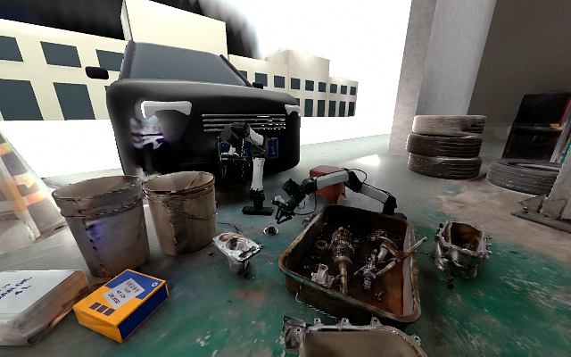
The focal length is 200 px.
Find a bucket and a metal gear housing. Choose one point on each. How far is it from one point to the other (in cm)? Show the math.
Bucket: at (105, 234), depth ≈ 73.7 cm
Metal gear housing: at (245, 251), depth ≈ 76.8 cm
Offset across the image ≈ 50.5 cm
Depth offset = 76.8 - 73.7 = 3.1 cm
Total distance = √(offset across the image² + depth offset²) = √(50.5² + 3.1²) = 50.6 cm
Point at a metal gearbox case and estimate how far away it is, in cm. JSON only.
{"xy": [463, 267], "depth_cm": 78.6}
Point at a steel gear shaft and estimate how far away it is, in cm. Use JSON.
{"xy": [342, 249], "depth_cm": 82.5}
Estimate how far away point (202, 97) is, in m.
1.287
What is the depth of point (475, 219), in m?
1.239
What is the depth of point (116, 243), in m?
0.766
